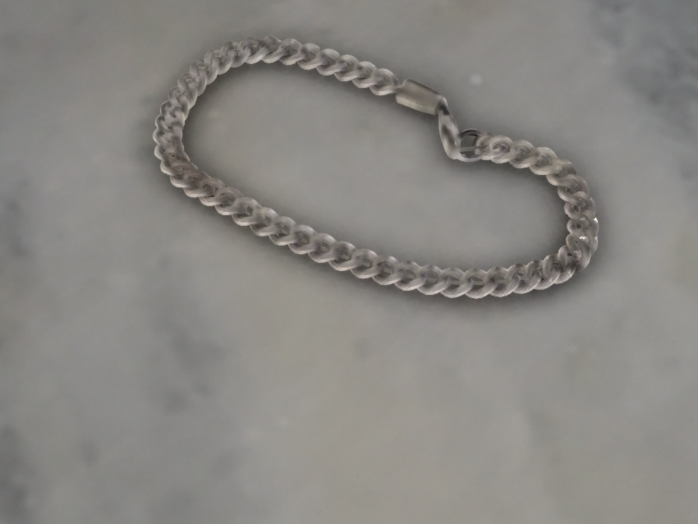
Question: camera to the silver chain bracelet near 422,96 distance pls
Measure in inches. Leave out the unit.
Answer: 7.2

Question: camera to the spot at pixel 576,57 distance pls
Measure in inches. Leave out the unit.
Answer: 7.5

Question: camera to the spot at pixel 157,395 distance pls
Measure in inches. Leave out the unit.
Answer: 6.4

